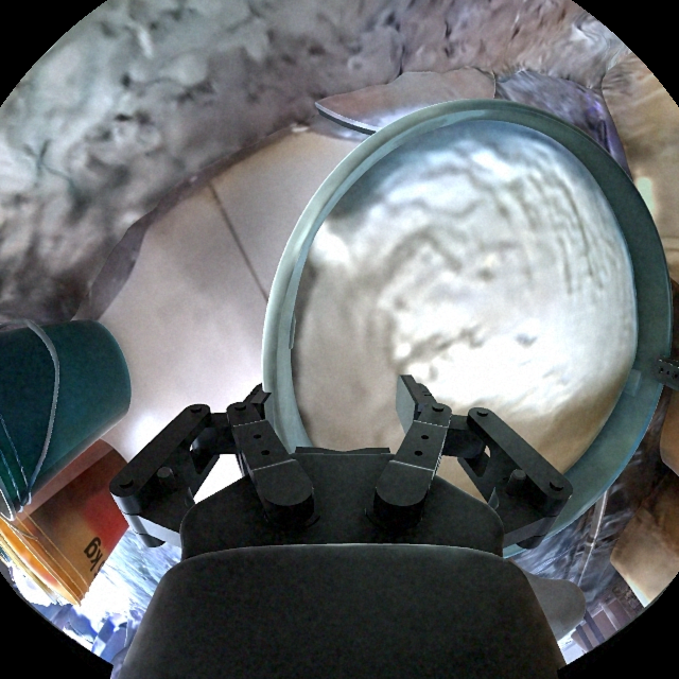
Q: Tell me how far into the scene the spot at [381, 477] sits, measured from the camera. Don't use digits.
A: Sixty-two millimetres.
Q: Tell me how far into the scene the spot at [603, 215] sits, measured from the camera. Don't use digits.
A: One hundred thirty-five millimetres.
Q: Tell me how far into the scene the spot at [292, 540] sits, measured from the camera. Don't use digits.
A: Fifty-one millimetres.
